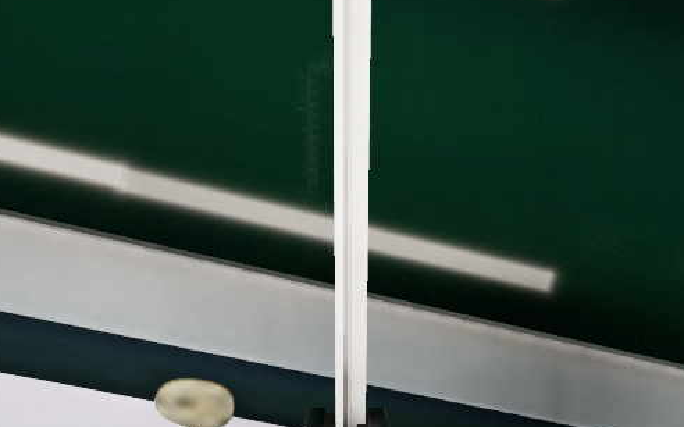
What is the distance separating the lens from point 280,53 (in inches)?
9.45

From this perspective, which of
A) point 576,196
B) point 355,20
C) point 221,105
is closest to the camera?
point 355,20

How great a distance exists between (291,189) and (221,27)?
0.074 metres

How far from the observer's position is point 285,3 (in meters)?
0.237

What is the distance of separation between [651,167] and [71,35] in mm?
262

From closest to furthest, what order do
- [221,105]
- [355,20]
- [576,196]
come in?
[355,20] → [221,105] → [576,196]

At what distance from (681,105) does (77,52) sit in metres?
0.268

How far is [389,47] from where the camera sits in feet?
0.801

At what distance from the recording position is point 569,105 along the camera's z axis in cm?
25.6

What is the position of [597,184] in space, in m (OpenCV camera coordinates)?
(0.119, -0.014, 0.264)

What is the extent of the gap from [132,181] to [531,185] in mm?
178

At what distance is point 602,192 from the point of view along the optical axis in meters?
0.264

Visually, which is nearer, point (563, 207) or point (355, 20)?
point (355, 20)

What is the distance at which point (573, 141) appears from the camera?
0.849 feet

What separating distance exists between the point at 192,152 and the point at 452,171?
0.115 m

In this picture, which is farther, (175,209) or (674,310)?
(674,310)

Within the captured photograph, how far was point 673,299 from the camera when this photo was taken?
27.7cm

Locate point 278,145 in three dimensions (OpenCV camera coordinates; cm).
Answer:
(-2.8, -3.0, 24.6)

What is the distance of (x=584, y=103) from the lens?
0.256 m

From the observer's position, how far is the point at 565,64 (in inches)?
9.95

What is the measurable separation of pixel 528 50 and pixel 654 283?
0.423ft

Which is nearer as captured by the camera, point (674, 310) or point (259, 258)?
point (259, 258)

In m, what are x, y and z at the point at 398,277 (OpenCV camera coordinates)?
(0.026, 0.030, 0.262)
